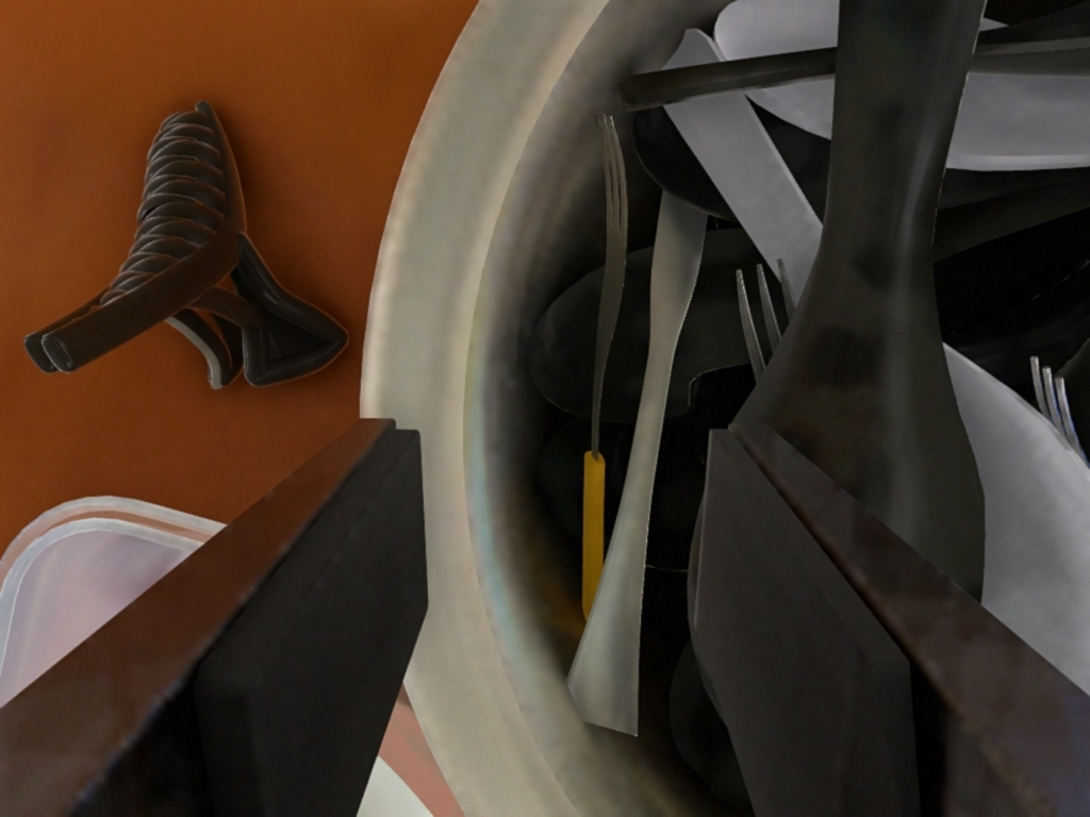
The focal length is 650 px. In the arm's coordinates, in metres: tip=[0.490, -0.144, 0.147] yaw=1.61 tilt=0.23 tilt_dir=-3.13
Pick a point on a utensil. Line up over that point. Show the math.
Utensil: at (613, 615)
Spot straight below the gripper: (558, 431)
Gap right in the picture ≈ 0.013 m
Gap up in the picture ≈ -0.036 m
Picture right, in the arm's axes = (cos(yaw), sin(yaw)) = (cos(1.61), sin(1.61)) = (-0.039, 0.999)
Picture up, in the arm's axes = (-sin(yaw), cos(yaw)) = (-0.999, -0.039)
Move = gap right × picture right + gap up × picture up = 0.013 × (-0.039, 0.999) + (-0.036) × (-0.999, -0.039) = (0.035, 0.014) m
Goal = tip + move = (0.490, -0.144) + (0.035, 0.014) = (0.525, -0.130) m
Distance to move = √(0.035² + 0.014²) = 0.038 m
Lined up to begin with (within 0.02 m)? 0.038 ≥ 0.02, so no
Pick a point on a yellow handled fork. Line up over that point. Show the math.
Yellow handled fork: at (591, 468)
Spot straight below the gripper: (558, 431)
Gap right in the picture ≈ 0.009 m
Gap up in the picture ≈ -0.006 m
Picture right, in the arm's axes = (cos(yaw), sin(yaw)) = (cos(1.61), sin(1.61)) = (-0.039, 0.999)
Picture up, in the arm's axes = (-sin(yaw), cos(yaw)) = (-0.999, -0.039)
Move = gap right × picture right + gap up × picture up = 0.009 × (-0.039, 0.999) + (-0.006) × (-0.999, -0.039) = (0.006, 0.009) m
Goal = tip + move = (0.490, -0.144) + (0.006, 0.009) = (0.496, -0.135) m
Distance to move = √(0.006² + 0.009²) = 0.011 m
Lined up to begin with (within 0.02 m)? 0.011 < 0.02, so yes
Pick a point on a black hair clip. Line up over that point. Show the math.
Black hair clip: at (186, 278)
Spot straight below the gripper: (558, 431)
Gap right in the picture ≈ -0.086 m
Gap up in the picture ≈ 0.037 m
Picture right, in the arm's axes = (cos(yaw), sin(yaw)) = (cos(1.61), sin(1.61)) = (-0.039, 0.999)
Picture up, in the arm's axes = (-sin(yaw), cos(yaw)) = (-0.999, -0.039)
Move = gap right × picture right + gap up × picture up = -0.086 × (-0.039, 0.999) + 0.037 × (-0.999, -0.039) = (-0.034, -0.087) m
Goal = tip + move = (0.490, -0.144) + (-0.034, -0.087) = (0.456, -0.231) m
Distance to move = √((-0.034)² + (-0.087)²) = 0.093 m
Lined up to begin with (within 0.02 m)? 0.093 ≥ 0.02, so no
